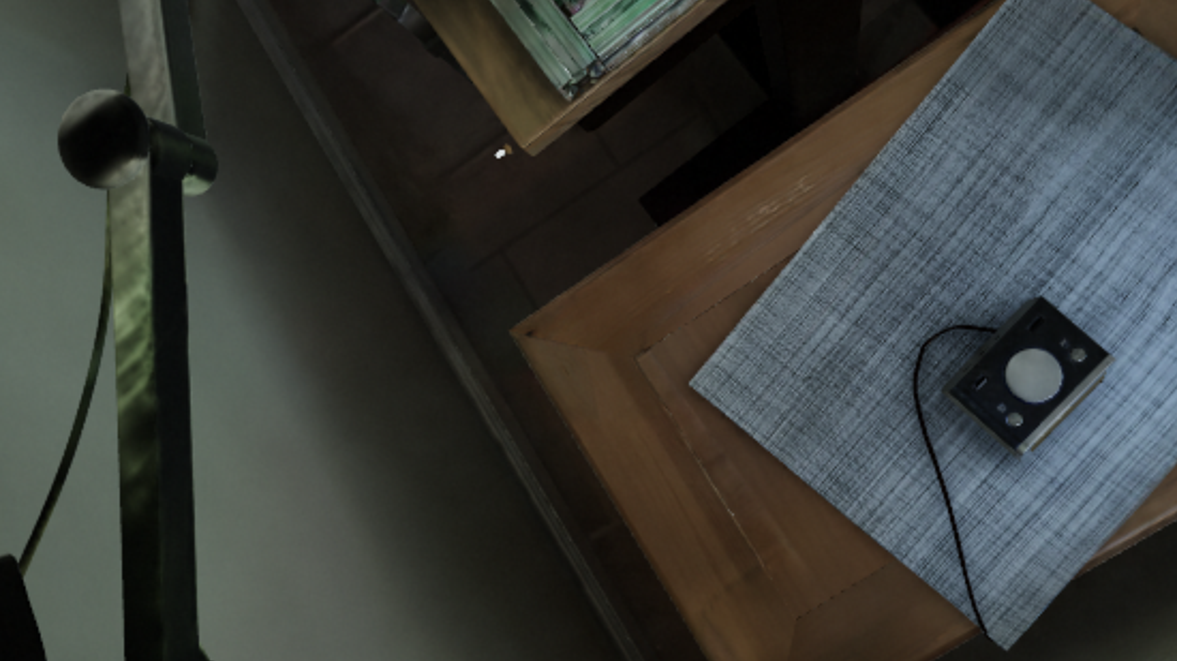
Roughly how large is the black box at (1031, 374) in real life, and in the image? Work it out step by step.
Actual size ≈ 10.1 cm
Edges: (980, 426), (1079, 327)
Size in the image = √((1079 − 980)² + (426 − 327)²) = 140 px
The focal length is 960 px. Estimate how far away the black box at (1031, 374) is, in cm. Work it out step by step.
Depth = focal length × actual size / size in the image = 960 × 10.1 / 140 = 69.3 cm
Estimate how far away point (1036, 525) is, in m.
0.761
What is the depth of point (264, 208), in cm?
118.3
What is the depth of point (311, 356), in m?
1.069
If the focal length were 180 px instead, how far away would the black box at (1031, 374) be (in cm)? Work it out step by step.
Depth = focal length × actual size / size in the image = 180 × 10.1 / 140 = 13.0 cm
